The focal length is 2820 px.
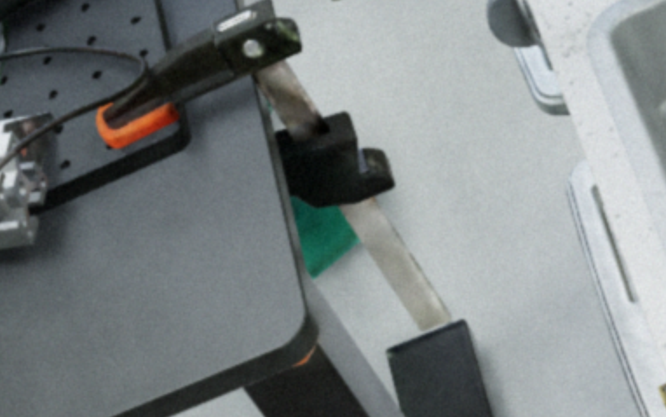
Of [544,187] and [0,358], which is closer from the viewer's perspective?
[0,358]

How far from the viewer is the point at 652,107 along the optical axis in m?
1.609

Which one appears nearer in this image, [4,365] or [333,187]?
[4,365]

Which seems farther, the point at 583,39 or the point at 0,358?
the point at 583,39

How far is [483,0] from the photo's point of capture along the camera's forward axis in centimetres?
246.0

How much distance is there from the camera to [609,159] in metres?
1.524

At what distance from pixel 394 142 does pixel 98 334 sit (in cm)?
110.0

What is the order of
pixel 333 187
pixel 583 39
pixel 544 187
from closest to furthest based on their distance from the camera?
1. pixel 333 187
2. pixel 583 39
3. pixel 544 187

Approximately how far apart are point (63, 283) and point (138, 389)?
0.086 metres

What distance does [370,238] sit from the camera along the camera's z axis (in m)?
1.457

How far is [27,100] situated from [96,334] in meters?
0.157

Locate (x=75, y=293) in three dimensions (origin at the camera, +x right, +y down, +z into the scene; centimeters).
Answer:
(-12.2, 4.1, 133.7)

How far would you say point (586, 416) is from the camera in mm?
2144

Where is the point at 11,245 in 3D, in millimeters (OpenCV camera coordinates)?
(-154, 18, 1351)

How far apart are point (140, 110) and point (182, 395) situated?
158mm

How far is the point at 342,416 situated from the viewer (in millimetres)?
1715

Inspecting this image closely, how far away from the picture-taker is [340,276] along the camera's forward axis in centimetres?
232.7

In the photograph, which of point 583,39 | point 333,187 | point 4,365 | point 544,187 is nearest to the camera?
point 4,365

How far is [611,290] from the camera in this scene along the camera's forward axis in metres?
1.639

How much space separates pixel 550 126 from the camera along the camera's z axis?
7.676 feet

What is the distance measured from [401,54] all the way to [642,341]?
883 mm

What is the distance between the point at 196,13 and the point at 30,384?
8.83 inches

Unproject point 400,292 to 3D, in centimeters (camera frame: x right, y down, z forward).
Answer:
(3.5, 4.4, 149.0)
